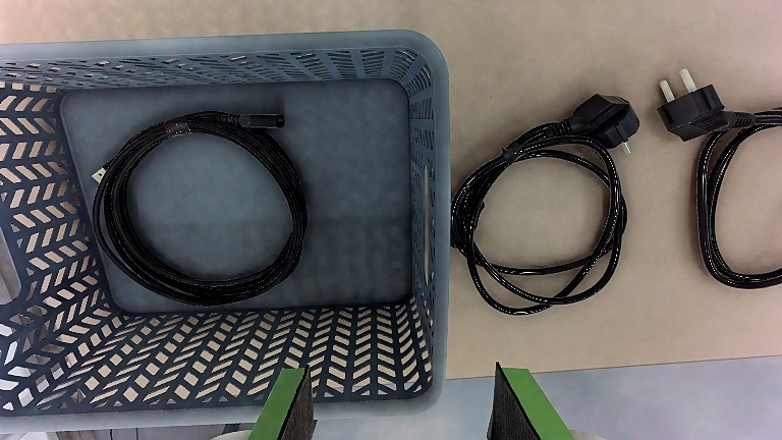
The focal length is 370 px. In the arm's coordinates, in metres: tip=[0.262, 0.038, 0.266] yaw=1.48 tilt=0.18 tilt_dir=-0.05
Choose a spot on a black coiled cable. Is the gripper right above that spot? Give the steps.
Black coiled cable: pixel (602, 121)
Where the gripper would land: (392, 212)
Offset right in the picture ≈ 0.160 m
Offset up in the picture ≈ 0.078 m
Picture right, in the arm's axes = (cos(yaw), sin(yaw)) = (cos(1.48), sin(1.48)) = (0.091, 0.996)
Picture up, in the arm's axes = (-sin(yaw), cos(yaw)) = (-0.996, 0.091)
Move = offset right × picture right + offset up × picture up = 0.160 × (0.091, 0.996) + 0.078 × (-0.996, 0.091) = (-0.063, 0.166) m
Target = tip + move = (0.262, 0.038) + (-0.063, 0.166) = (0.199, 0.204) m
Length of the move = √((-0.063)² + 0.166²) = 0.178 m
Lined up (within 0.02 m)? 0.178 ≥ 0.02, so no
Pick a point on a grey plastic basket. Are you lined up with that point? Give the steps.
Grey plastic basket: pixel (356, 143)
Where the gripper would land: (392, 212)
Offset right in the picture ≈ -0.030 m
Offset up in the picture ≈ 0.061 m
Picture right, in the arm's axes = (cos(yaw), sin(yaw)) = (cos(1.48), sin(1.48)) = (0.091, 0.996)
Picture up, in the arm's axes = (-sin(yaw), cos(yaw)) = (-0.996, 0.091)
Move = offset right × picture right + offset up × picture up = -0.030 × (0.091, 0.996) + 0.061 × (-0.996, 0.091) = (-0.063, -0.024) m
Target = tip + move = (0.262, 0.038) + (-0.063, -0.024) = (0.199, 0.014) m
Length of the move = √((-0.063)² + (-0.024)²) = 0.067 m
Lined up (within 0.02 m)? 0.067 ≥ 0.02, so no
